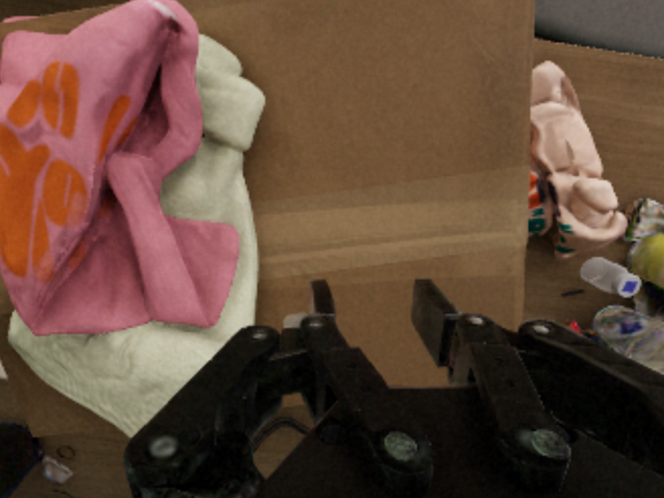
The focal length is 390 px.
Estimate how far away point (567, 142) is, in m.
0.469
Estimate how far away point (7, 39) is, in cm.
26.7
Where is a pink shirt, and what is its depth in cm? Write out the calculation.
Position in the image: (45, 211)
Endpoints: (70, 30), (130, 327)
Span in pixels = sqrt((130 - 70)**2 + (327 - 30)**2) = 303 px
Physical span ~ 18.7 cm
Distance from the camera = focal length * physical span / span in pixels = 390 * 18.7 / 303 = 24.1 cm
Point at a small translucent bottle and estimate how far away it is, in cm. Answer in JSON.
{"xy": [620, 284], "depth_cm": 51.6}
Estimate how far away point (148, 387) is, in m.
0.294
